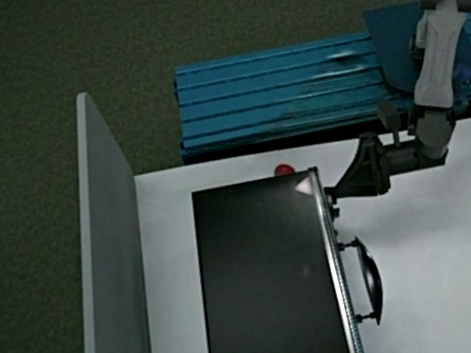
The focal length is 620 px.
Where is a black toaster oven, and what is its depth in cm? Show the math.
Location: (265, 230)
Opposite edges: (199, 275), (372, 257)
Size in the image = √((372 − 199)² + (275 − 257)²) = 174 px
Physical size ≈ 27.6 cm
Distance from the camera = focal length × physical size ÷ size in the image = 620 × 27.6 ÷ 174 = 98.3 cm
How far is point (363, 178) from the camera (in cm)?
110.4
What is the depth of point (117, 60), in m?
2.27
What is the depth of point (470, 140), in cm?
134.8
